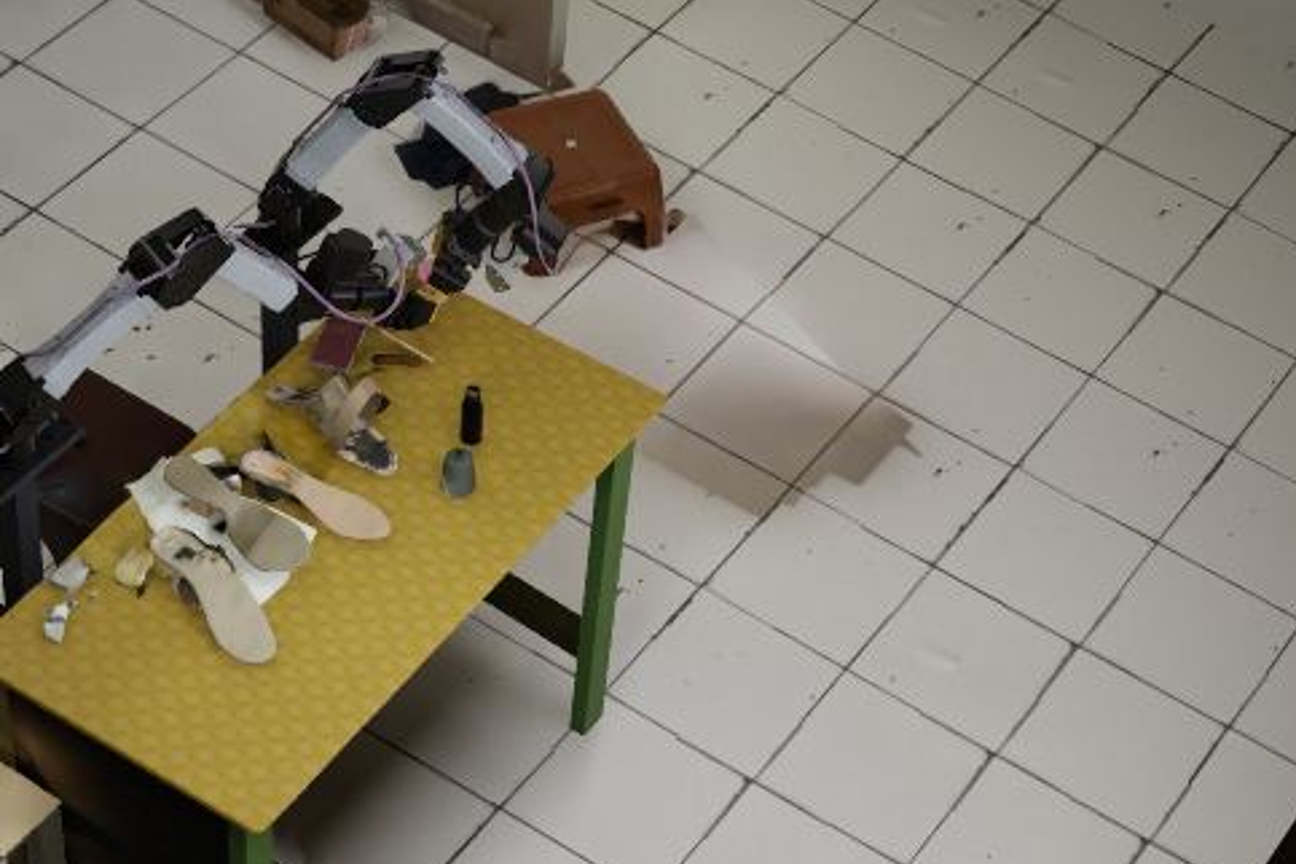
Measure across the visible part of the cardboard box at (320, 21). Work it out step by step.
True span ≈ 22.3 cm
Opposite edges: (273, 21), (385, 21)
Span in pixels = 385 − 273 = 112 px
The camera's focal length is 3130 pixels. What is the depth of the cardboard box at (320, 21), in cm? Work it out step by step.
Distance from the camera = focal length × true span ÷ span in pixels = 3130 × 22.3 ÷ 112 = 623.2 cm
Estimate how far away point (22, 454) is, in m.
4.383
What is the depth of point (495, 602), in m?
5.130
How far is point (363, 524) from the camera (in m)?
4.438
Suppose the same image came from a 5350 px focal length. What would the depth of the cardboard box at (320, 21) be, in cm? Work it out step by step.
Distance from the camera = focal length × true span ÷ span in pixels = 5350 × 22.3 ÷ 112 = 1065.2 cm
